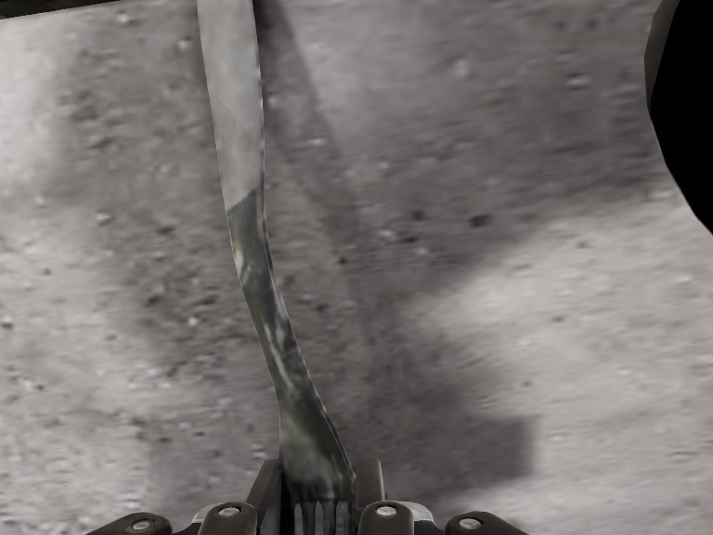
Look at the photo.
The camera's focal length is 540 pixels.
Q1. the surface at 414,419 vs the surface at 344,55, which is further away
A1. The surface at 414,419 is more distant.

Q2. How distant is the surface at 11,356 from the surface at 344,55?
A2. That's roughly 153 mm.

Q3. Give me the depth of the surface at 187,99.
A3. Estimated at 170 mm.

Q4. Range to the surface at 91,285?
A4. 184 mm or so.

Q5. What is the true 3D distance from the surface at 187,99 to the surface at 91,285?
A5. Estimated: 71 mm.

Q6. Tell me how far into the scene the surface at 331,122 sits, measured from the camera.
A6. Looks like 172 mm.

